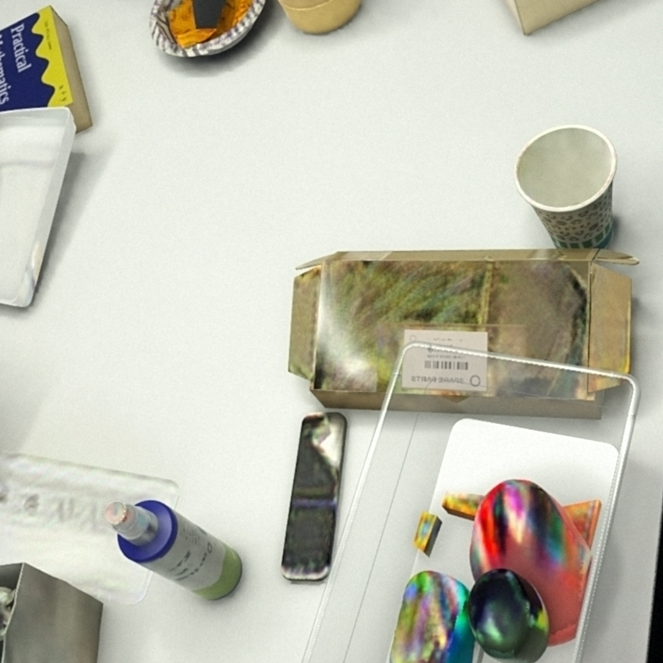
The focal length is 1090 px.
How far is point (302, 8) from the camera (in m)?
1.22
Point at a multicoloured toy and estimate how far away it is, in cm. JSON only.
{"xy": [435, 659], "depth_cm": 84.7}
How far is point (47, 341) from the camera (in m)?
1.17
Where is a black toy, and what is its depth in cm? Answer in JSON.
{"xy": [499, 595], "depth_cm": 83.1}
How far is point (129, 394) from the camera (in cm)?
110.9
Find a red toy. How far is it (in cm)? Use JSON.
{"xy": [513, 529], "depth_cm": 86.1}
